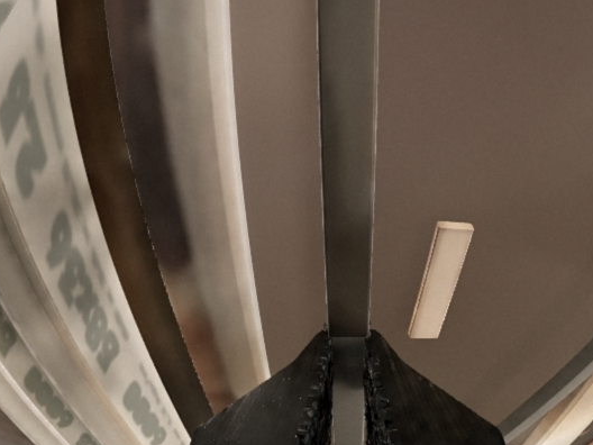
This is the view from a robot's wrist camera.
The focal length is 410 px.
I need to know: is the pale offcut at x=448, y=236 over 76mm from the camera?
Yes.
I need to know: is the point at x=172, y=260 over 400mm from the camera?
No.
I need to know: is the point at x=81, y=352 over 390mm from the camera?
No.
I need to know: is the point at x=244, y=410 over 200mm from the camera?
No.
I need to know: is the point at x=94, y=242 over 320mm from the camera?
No.
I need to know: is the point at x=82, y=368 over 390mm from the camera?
No.
